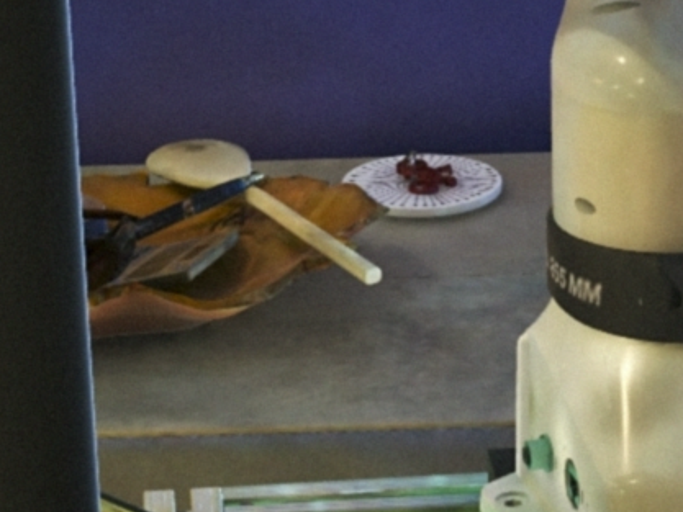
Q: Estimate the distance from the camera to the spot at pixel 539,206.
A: About 2.29 m.
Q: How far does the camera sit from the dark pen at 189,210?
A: About 2.14 m.
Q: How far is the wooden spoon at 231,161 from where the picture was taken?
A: About 2.24 m.
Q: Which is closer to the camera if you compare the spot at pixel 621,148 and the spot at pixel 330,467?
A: The spot at pixel 621,148.
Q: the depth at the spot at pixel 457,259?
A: About 2.21 m.
